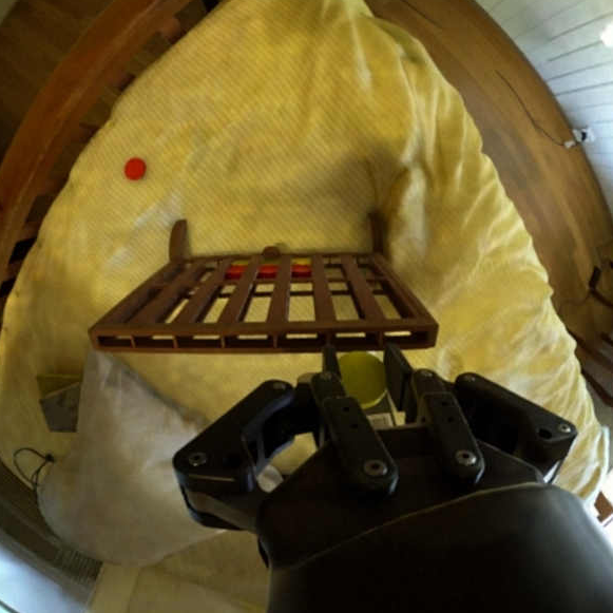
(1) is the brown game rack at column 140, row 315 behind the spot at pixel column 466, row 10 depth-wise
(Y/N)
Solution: N.
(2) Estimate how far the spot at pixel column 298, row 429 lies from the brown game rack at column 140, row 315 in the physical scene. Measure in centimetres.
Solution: 16.8 cm.
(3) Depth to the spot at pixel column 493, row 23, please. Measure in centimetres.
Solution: 82.1 cm.
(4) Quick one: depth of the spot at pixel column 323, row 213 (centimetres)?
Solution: 41.0 cm.
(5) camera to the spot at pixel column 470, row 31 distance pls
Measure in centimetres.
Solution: 86.0 cm.
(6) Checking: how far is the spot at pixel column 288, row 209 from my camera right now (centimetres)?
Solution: 40.7 cm.
